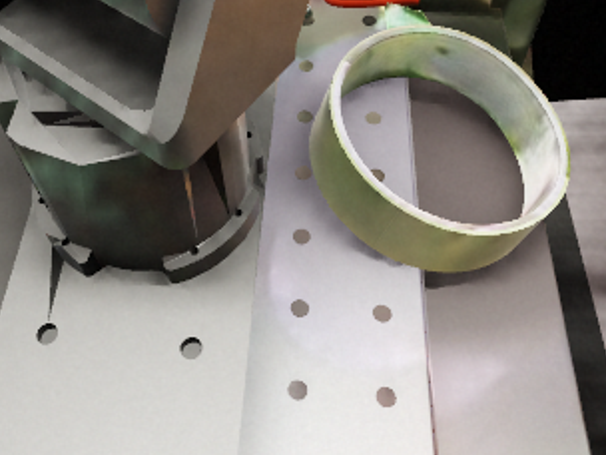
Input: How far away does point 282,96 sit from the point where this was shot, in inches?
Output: 10.8 inches.
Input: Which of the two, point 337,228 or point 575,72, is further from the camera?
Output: Looks like point 575,72.
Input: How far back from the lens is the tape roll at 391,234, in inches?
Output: 9.1 inches, roughly.
